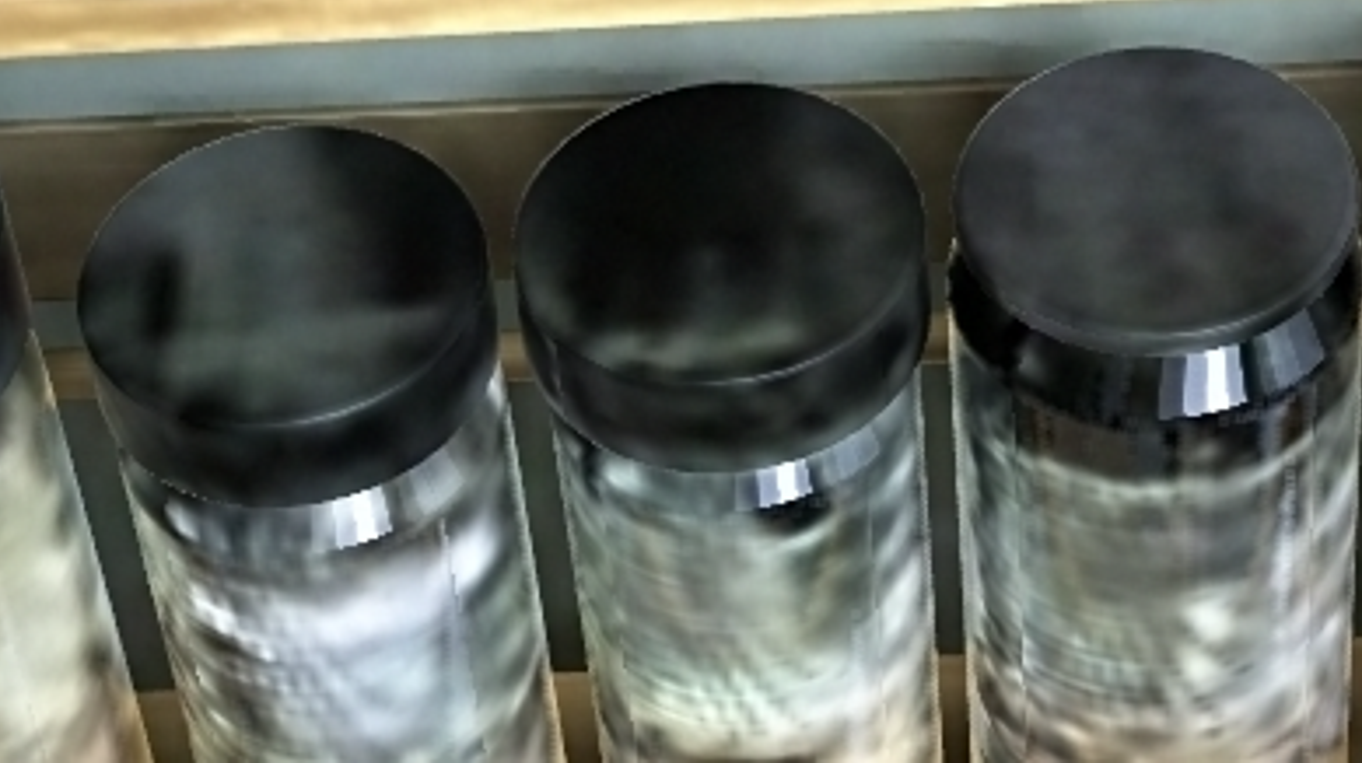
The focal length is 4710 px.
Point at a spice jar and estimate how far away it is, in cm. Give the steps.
Location: (1206, 575)
Edges: (953, 404), (1361, 404)
Apparent span = 1361 − 953 = 408 px
Real span ≈ 4.6 cm
Depth = focal length × real span ÷ apparent span = 4710 × 4.6 ÷ 408 = 53.1 cm
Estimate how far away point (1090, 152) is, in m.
0.52
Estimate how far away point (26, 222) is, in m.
0.60
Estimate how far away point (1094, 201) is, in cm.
51.7
